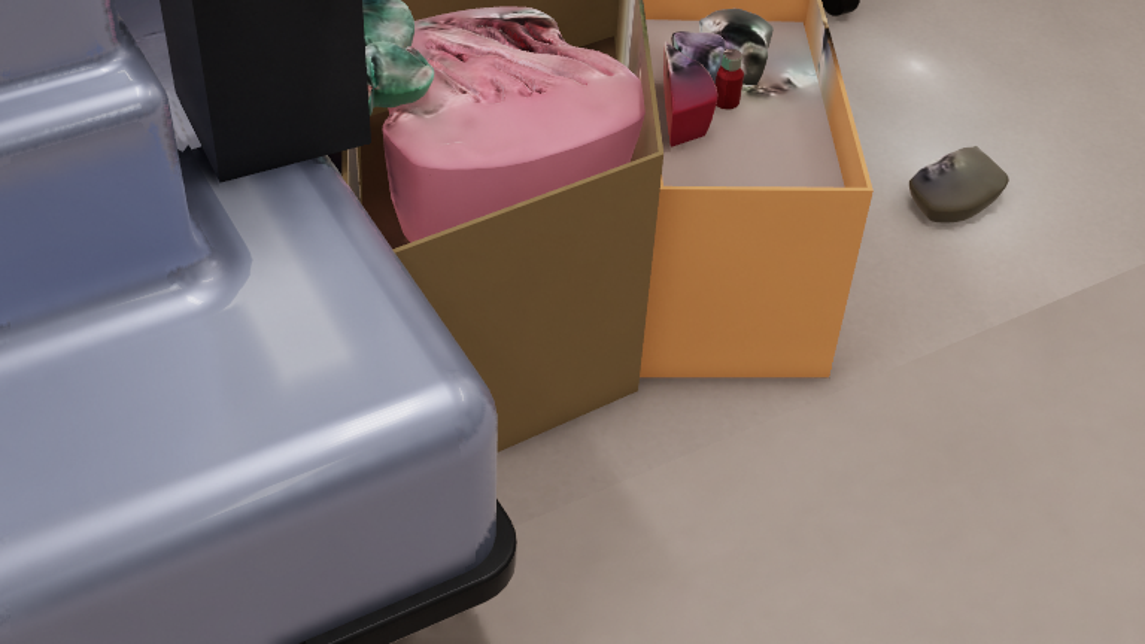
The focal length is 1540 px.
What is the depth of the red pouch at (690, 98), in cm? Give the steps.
Actual size ≈ 9.0 cm
Opposite edges: (687, 56), (694, 140)
Size in the image = √((694 − 687)² + (140 − 56)²) = 84 px
Distance from the camera = focal length × actual size / size in the image = 1540 × 9.0 / 84 = 165.0 cm
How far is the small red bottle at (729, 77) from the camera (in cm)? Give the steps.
Actual size ≈ 6.6 cm
Opposite edges: (724, 108), (734, 49)
Size in the image = √((734 − 724)² + (108 − 49)²) = 60 px
Distance from the camera = focal length × actual size / size in the image = 1540 × 6.6 / 60 = 169.4 cm
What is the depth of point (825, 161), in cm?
161.9
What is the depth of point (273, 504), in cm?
113.1
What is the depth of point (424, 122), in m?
1.492
